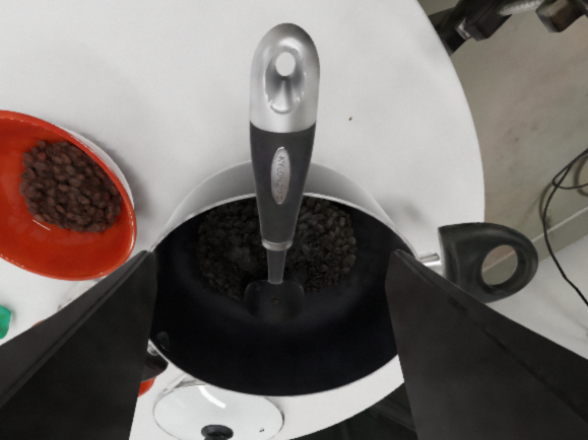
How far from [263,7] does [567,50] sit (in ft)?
3.76

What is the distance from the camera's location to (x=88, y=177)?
0.26m

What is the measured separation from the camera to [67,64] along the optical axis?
0.22m

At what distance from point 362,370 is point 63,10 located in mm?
409

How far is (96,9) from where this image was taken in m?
0.21

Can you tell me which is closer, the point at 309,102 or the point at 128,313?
the point at 128,313

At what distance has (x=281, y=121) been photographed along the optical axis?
11.4cm

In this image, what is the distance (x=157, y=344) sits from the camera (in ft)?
0.82

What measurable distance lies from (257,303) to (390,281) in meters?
0.29

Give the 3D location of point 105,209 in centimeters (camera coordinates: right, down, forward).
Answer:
(-20.4, -1.1, 28.1)

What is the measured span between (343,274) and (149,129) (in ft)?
0.85

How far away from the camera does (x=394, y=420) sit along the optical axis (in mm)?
802

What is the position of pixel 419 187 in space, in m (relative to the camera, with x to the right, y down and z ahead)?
(0.123, -0.032, 0.307)

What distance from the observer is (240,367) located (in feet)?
1.03

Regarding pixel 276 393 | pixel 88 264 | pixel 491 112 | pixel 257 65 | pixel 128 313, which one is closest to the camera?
pixel 128 313

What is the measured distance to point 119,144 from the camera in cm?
25.5

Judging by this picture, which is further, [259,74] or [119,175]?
[119,175]
